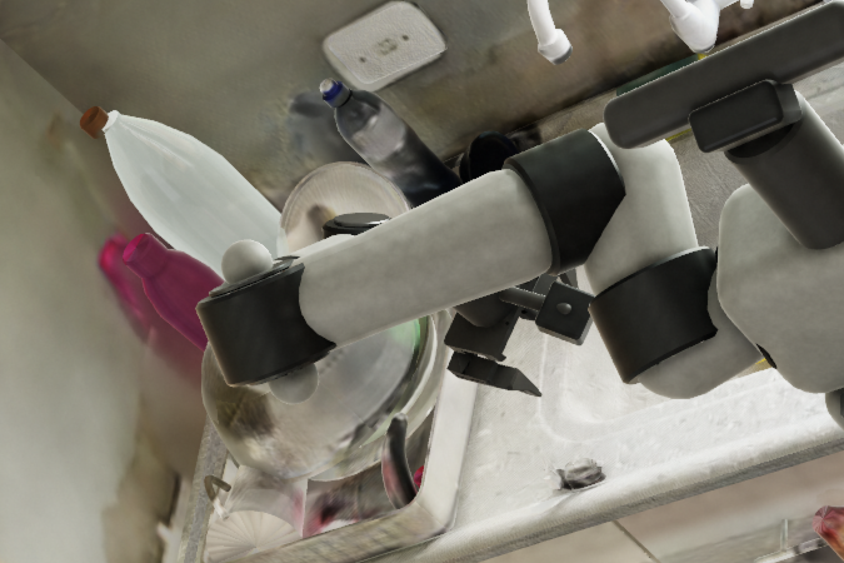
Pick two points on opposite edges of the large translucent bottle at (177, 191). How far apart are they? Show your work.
Physical size ~ 10.6 cm
Edges: (147, 222), (217, 152)
Apparent size = sqrt((217 - 147)**2 + (222 - 152)**2) = 99 px
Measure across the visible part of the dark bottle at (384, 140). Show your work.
Physical size ~ 5.9 cm
Edges: (364, 160), (405, 121)
Apparent size = sqrt((405 - 364)**2 + (160 - 121)**2) = 57 px
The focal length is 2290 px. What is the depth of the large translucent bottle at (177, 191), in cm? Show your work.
Depth = focal length * physical size / apparent size = 2290 * 10.6 / 99 = 245.2 cm
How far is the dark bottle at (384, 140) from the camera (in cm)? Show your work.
Depth = focal length * physical size / apparent size = 2290 * 5.9 / 57 = 237.0 cm
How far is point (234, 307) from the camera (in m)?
1.532
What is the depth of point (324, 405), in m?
2.243
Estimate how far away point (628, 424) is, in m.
2.141
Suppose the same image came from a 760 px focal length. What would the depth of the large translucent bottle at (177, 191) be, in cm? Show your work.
Depth = focal length * physical size / apparent size = 760 * 10.6 / 99 = 81.4 cm
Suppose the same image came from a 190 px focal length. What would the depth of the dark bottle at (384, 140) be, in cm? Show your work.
Depth = focal length * physical size / apparent size = 190 * 5.9 / 57 = 19.7 cm
